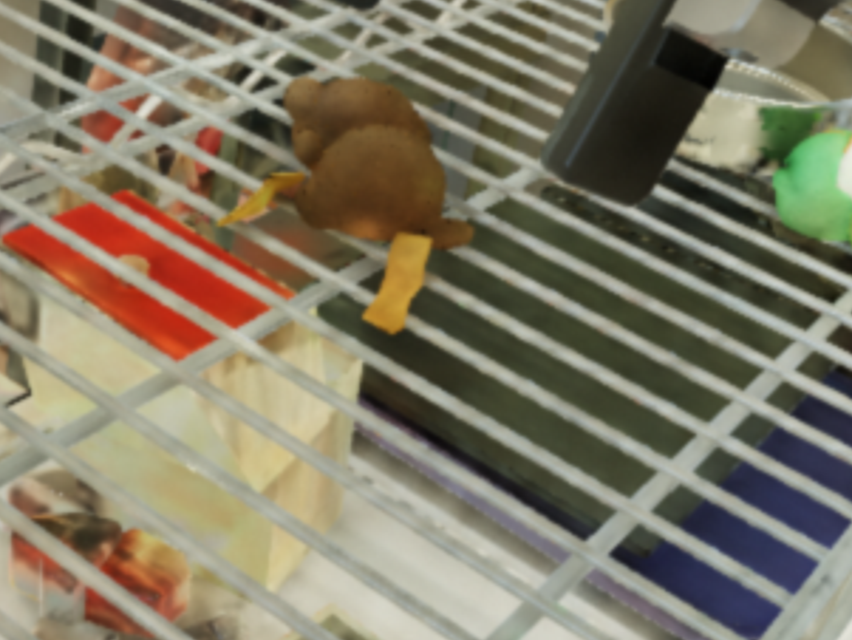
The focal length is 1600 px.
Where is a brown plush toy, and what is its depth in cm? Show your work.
Location: (394, 154)
Opposite edges: (308, 224), (438, 159)
Size in the image = sqrt((438 - 308)^2 + (224 - 159)^2) = 145 px
Physical size ≈ 4.0 cm
Distance from the camera = focal length * physical size / size in the image = 1600 * 4.0 / 145 = 44.1 cm
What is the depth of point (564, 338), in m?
1.110
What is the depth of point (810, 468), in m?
1.048
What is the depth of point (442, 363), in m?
1.057
